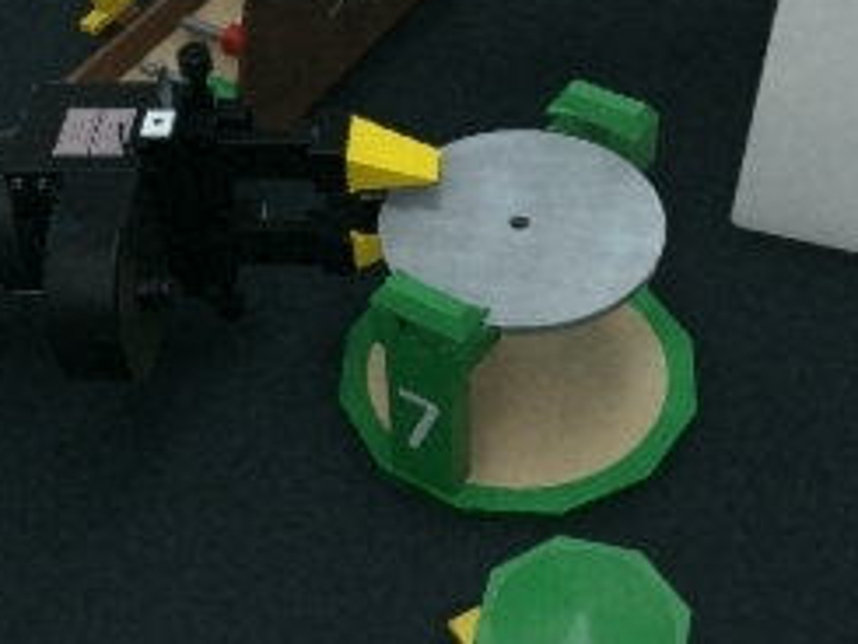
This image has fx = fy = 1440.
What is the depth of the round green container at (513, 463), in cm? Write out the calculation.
Physical span ≈ 15.0 cm
Edge pixels: (340, 388), (696, 413)
Span in pixels = sqrt((696 - 340)^2 + (413 - 388)^2) = 357 px
Depth = focal length * physical span / span in pixels = 1440 * 15.0 / 357 = 60.5 cm
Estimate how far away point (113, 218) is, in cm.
53.4
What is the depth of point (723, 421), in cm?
60.5
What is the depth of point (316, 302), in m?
0.677
